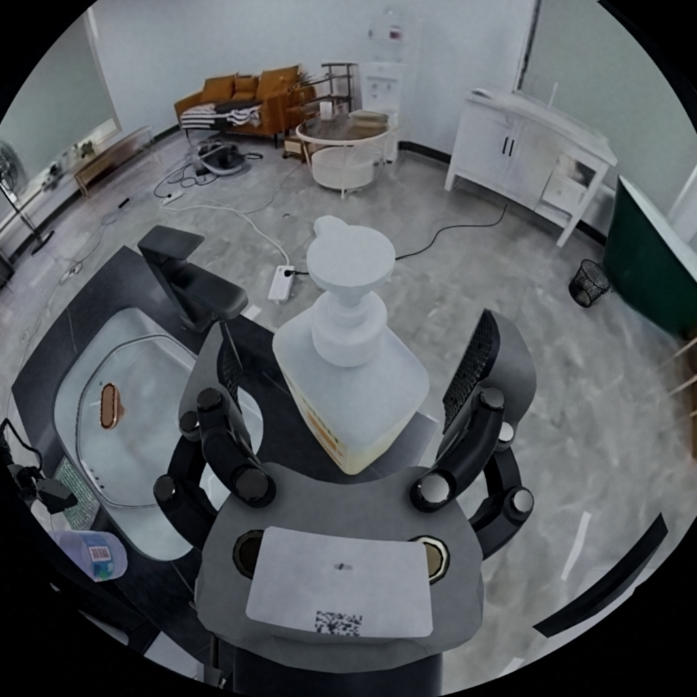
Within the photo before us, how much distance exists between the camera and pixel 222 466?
64 millimetres

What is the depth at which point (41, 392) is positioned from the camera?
0.38 m

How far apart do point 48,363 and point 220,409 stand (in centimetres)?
70.0

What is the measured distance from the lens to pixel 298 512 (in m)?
0.06

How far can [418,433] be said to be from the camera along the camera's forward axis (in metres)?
0.37

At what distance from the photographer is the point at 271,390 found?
15.82 inches

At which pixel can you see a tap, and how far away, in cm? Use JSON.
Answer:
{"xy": [161, 240], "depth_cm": 30.2}

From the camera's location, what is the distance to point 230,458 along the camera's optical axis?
6.5 centimetres

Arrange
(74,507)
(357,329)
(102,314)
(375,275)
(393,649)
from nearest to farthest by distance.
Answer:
(393,649)
(375,275)
(357,329)
(74,507)
(102,314)

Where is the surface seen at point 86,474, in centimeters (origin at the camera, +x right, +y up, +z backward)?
(-44.4, -21.4, -33.6)

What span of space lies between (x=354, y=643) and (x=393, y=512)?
35 millimetres

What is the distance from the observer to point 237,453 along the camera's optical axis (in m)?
0.07

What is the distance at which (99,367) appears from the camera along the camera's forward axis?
43.0 centimetres

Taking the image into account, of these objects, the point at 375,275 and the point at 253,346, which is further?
the point at 253,346

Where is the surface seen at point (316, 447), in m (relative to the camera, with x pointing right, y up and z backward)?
(-0.041, -0.126, -0.364)

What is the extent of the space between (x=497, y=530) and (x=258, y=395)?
1.223 feet

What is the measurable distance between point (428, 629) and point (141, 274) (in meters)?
0.70

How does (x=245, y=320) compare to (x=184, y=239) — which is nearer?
(x=184, y=239)
